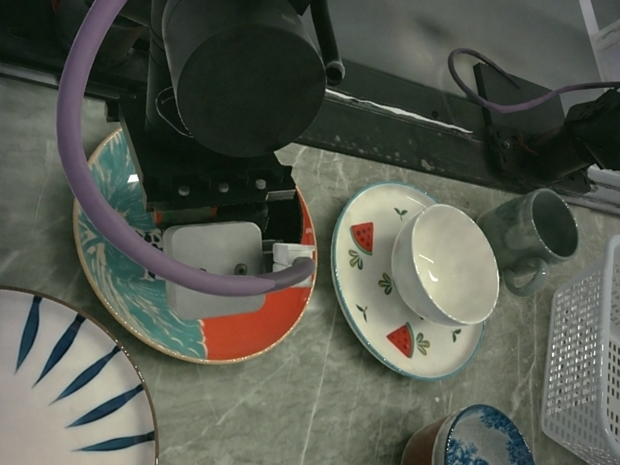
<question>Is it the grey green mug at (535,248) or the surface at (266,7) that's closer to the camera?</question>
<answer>The surface at (266,7).</answer>
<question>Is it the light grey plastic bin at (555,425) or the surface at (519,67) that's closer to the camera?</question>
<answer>The light grey plastic bin at (555,425).</answer>
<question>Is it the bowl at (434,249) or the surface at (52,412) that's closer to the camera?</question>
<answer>The surface at (52,412).</answer>
